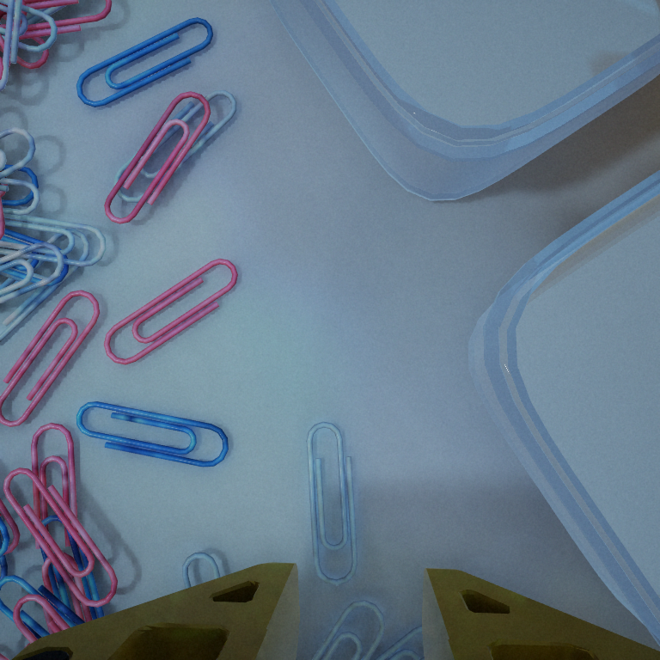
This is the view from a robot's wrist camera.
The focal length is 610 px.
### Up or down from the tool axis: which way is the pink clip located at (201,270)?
Up.

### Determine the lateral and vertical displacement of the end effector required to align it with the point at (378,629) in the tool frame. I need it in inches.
Right 0.2 inches / down 0.9 inches.

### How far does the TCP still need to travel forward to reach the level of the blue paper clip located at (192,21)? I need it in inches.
2.7 inches.

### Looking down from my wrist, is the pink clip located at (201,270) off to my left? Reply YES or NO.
YES.

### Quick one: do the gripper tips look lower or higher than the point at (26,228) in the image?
Lower.

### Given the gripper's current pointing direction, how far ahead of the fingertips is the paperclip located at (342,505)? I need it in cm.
2.5 centimetres.

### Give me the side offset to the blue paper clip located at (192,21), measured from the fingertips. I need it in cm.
Left 3.7 centimetres.

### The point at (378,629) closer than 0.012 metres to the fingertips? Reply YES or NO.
NO.

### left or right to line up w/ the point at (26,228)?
Left.

